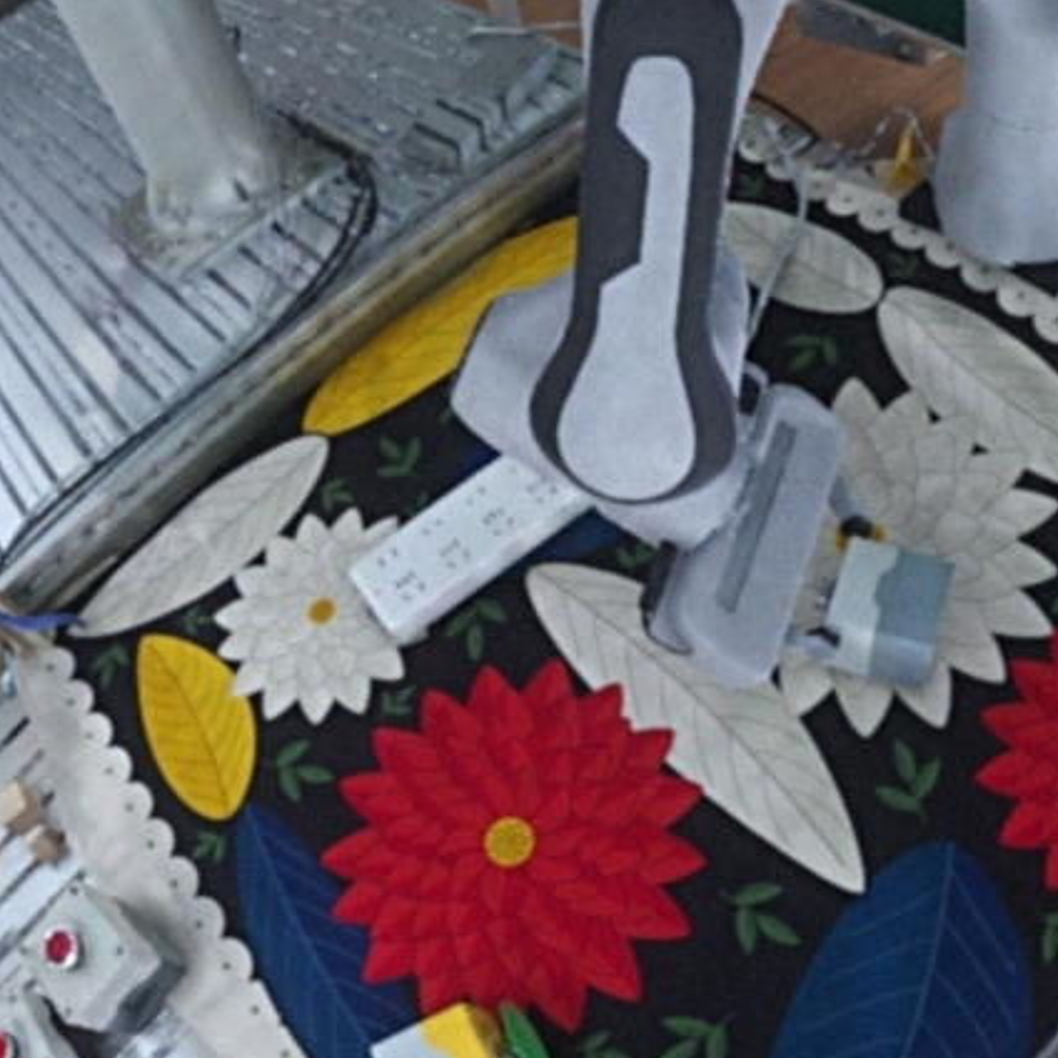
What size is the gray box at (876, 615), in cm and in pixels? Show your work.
True span ≈ 9.2 cm
Endpoints: (861, 673), (895, 546)
Span in the image = √((895 − 861)² + (673 − 546)²) = 131 px
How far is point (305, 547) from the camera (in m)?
0.843
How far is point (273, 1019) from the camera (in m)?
0.653
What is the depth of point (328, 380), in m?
0.934
